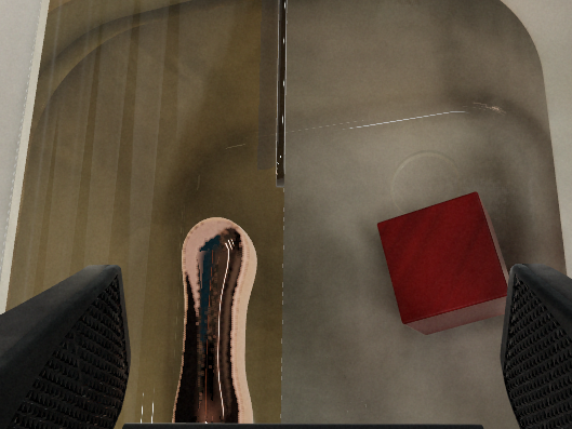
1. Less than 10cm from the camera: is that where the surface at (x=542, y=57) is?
no
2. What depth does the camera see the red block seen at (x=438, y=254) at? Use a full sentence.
The range from the camera to the red block seen at (x=438, y=254) is 31.9cm.
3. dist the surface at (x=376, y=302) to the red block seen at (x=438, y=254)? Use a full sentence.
The distance separating the surface at (x=376, y=302) and the red block seen at (x=438, y=254) is roughly 6.6cm.
